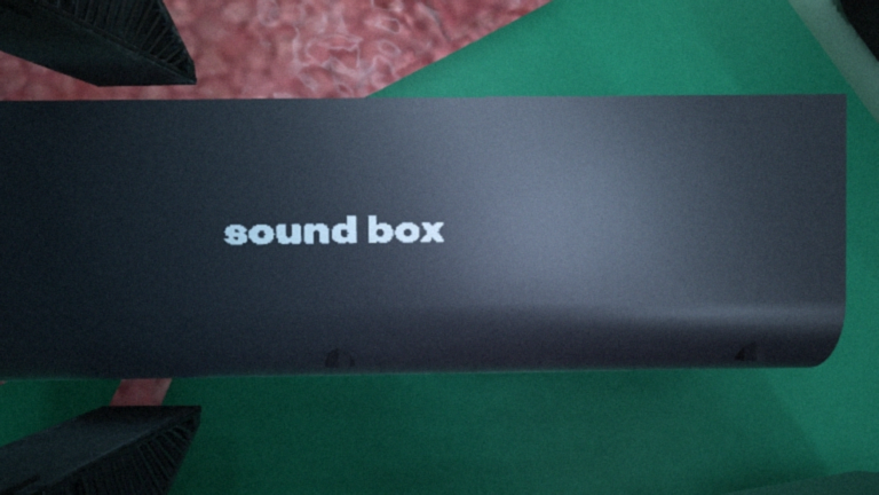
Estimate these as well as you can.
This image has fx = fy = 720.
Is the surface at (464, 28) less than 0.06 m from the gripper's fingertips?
no
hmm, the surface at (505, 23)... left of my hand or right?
I'd say right.
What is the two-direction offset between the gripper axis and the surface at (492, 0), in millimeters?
Move the gripper 82 mm right and 92 mm up.
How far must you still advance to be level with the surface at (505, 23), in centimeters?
7.0 cm along the approach axis.
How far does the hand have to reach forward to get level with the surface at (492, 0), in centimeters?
7.0 cm more.
